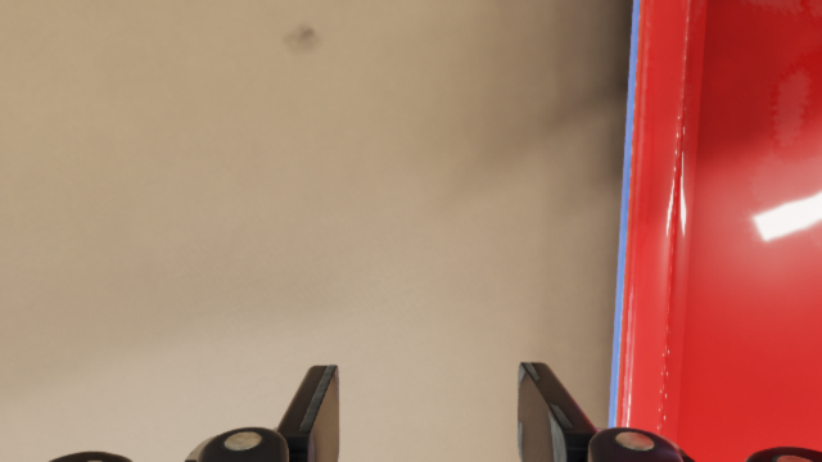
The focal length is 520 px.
Operator: Is the surface at 549,322 rightward of where the gripper currently is? Write 1 for yes and 0 for no.
Robot: 1
Operator: Which way should you move, and how far in each direction, so you point directly at the surface at 208,171?
Robot: left by 9.0 centimeters, then up by 5.5 centimeters
Operator: Determine the left-right offset of the surface at 482,421 from the fingertips.
Robot: right by 2.6 centimeters
Operator: Work out how far the surface at 208,171 is from the camera's viewpoint.
Robot: 22.2 centimeters
Operator: Moving forward 4.6 centimeters along where it's aimed, does the hand stay short of the surface at 482,421? Write 1 for yes and 0 for no.
Robot: 1
Operator: depth from camera for the surface at 549,322
Robot: 21.6 centimeters
